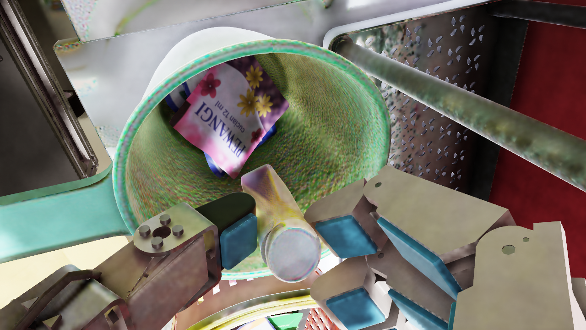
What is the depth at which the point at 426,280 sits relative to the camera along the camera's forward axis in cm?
12.4

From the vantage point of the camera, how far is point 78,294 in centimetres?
9.4

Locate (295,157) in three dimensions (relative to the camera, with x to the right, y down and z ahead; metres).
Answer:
(0.002, -0.006, 0.284)

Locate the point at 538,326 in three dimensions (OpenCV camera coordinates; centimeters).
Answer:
(4.8, 3.2, 6.6)

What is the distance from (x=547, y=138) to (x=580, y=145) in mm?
10

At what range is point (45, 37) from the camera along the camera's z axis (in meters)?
0.79

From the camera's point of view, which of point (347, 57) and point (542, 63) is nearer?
point (347, 57)

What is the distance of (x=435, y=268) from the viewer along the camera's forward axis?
0.10m

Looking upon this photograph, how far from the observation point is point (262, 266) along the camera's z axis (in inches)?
8.66

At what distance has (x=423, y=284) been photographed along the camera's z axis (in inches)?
4.88

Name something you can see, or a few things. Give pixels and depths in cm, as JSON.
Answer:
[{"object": "dark rack", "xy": [511, 30], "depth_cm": 33.7}, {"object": "pink sachet", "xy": [223, 125], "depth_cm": 25.4}]

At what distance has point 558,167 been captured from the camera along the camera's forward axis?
119mm

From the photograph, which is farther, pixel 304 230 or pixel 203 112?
pixel 203 112

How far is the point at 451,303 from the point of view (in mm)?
113

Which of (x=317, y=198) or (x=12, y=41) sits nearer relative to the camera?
(x=317, y=198)

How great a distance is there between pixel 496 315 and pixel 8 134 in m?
0.68

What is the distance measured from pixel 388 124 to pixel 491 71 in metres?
0.26

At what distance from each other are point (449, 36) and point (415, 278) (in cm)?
28.7
